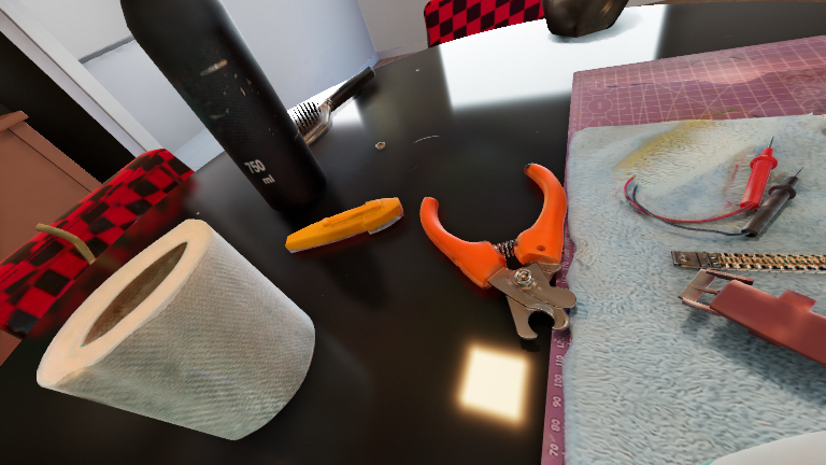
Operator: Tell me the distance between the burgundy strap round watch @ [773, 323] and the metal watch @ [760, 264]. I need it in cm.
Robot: 5.3 centimeters
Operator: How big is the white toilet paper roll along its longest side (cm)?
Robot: 11.0 centimeters
